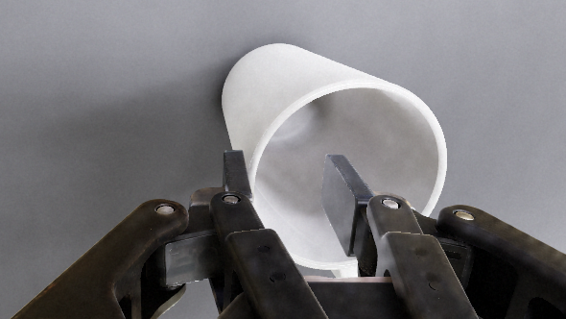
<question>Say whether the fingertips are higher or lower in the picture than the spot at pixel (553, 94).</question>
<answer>The fingertips are lower in the picture.</answer>
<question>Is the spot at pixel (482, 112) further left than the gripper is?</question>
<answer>No.</answer>
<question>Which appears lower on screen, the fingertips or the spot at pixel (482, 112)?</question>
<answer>The fingertips are lower in the photo.</answer>
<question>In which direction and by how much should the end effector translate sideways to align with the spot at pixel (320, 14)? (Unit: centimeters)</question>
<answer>For the fingers to line up with the spot at pixel (320, 14), the hand should shift 4.5 cm to the right.</answer>
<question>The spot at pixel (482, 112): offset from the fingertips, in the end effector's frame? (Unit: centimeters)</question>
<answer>Measured from the fingertips in gripper coordinates, the spot at pixel (482, 112) lies 17.1 cm to the right, 2.3 cm down and 14.1 cm forward.</answer>
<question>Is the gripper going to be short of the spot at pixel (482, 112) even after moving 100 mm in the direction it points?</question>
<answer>Yes.</answer>
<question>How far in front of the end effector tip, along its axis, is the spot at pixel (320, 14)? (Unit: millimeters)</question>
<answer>The fingertips would draw level with the spot at pixel (320, 14) after a forward move of 129 mm.</answer>
